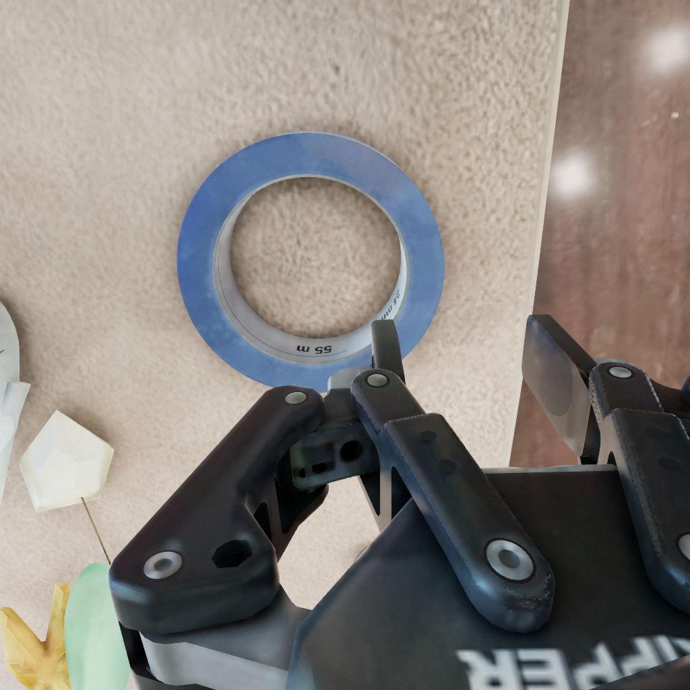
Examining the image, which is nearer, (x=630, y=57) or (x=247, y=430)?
(x=247, y=430)

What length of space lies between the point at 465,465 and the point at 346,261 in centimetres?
16.9

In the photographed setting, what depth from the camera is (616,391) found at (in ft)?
0.373

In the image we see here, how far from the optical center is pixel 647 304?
26.0 centimetres

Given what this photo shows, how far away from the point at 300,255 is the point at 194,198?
0.056m

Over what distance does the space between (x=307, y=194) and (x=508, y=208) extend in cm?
8.8

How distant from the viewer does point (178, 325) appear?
0.843ft

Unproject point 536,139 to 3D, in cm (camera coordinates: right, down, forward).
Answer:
(8.0, -8.6, 22.3)

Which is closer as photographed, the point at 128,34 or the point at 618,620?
the point at 618,620

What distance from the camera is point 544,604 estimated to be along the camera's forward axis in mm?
65

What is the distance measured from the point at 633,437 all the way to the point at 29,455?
25.3cm

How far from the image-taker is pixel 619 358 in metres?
0.272

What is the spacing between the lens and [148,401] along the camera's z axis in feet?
0.900

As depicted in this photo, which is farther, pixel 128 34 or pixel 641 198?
pixel 641 198

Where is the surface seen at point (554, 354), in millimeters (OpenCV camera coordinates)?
(56, 2, 144)

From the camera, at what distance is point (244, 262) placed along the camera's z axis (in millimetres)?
244

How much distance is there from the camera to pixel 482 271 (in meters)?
0.246
